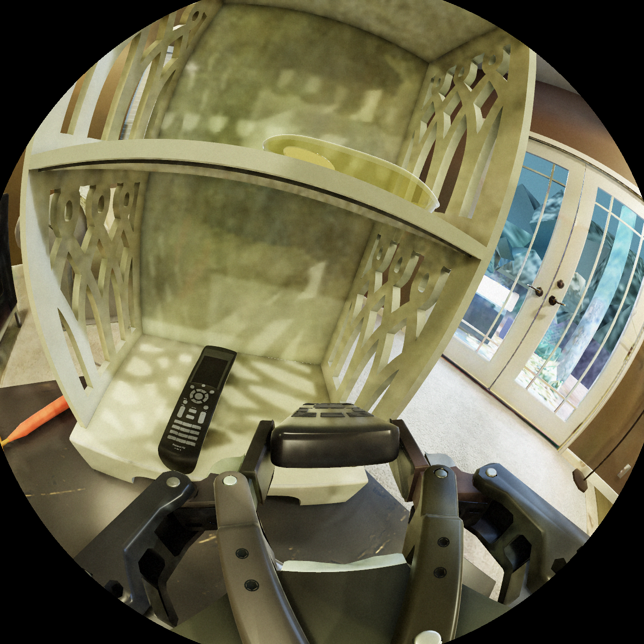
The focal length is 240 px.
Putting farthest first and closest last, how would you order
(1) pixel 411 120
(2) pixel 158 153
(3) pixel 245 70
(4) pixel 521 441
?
1. (4) pixel 521 441
2. (1) pixel 411 120
3. (3) pixel 245 70
4. (2) pixel 158 153

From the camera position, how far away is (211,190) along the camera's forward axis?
281 millimetres

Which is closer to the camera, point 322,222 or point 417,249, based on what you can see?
point 417,249

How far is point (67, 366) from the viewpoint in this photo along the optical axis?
0.497 ft

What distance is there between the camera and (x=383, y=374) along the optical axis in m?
0.27

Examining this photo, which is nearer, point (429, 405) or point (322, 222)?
point (322, 222)

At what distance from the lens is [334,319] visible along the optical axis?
1.423 feet

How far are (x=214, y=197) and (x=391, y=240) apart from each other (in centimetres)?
26.1

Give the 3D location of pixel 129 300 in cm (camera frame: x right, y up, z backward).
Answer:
(-32.8, 3.7, -31.0)

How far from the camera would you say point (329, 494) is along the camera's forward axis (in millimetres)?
278

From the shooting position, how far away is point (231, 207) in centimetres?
30.1

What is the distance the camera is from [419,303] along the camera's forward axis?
0.23m

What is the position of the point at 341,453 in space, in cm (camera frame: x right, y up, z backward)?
(0.7, -5.0, -8.1)

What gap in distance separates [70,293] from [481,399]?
2.64 meters

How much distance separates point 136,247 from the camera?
0.28 m

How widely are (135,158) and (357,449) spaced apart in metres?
0.19

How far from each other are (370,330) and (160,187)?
0.39m
